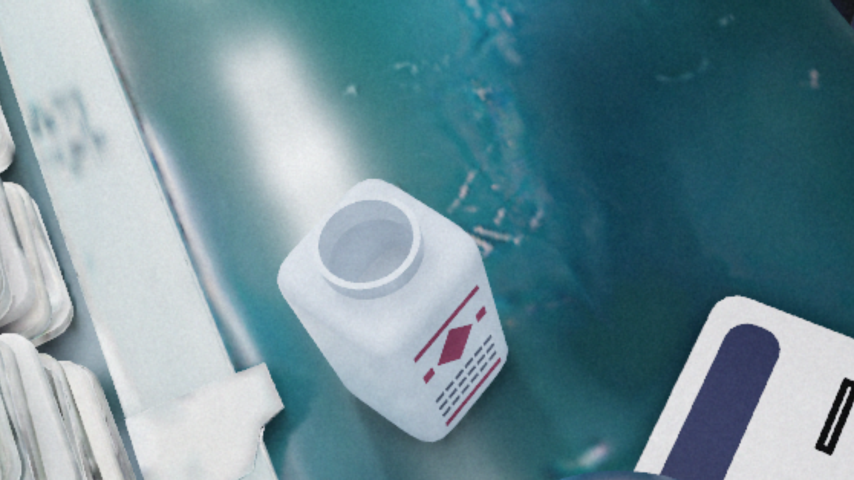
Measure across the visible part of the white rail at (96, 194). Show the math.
Actual size ≈ 4.6 cm
Edges: (55, 209), (156, 174)
Size in pixels = √((156 - 55)² + (209 - 174)²) = 107 px
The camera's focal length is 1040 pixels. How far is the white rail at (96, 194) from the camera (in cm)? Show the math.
Distance from the camera = focal length · actual size / size in pixels = 1040 · 4.6 / 107 = 44.7 cm
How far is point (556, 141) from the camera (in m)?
0.462
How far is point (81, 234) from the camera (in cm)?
45.1
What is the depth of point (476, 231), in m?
0.446
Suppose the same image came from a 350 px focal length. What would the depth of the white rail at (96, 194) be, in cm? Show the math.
Distance from the camera = focal length · actual size / size in pixels = 350 · 4.6 / 107 = 15.0 cm
